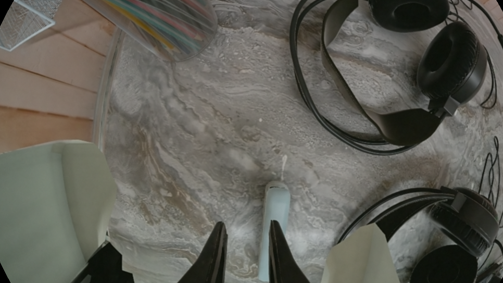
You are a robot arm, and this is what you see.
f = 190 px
The clear pencil jar, left or right of the fingertips, and how much? No need to be exact.
=> 0.06 metres to the left.
The spot at pixel x=139, y=164, left or right of the fingertips, and how much? No need to be exact.
=> 0.13 metres to the left.
The spot at pixel x=208, y=132, left or right of the fingertips, and how much? No need to be exact.
=> 0.04 metres to the left.
The spot at pixel x=166, y=109, left or right of the fingertips, and how much? No need to be exact.
=> 0.09 metres to the left.
How far ahead, along the approach direction, is the clear pencil jar from the gripper fingers? No need to be exact.
=> 0.07 metres.
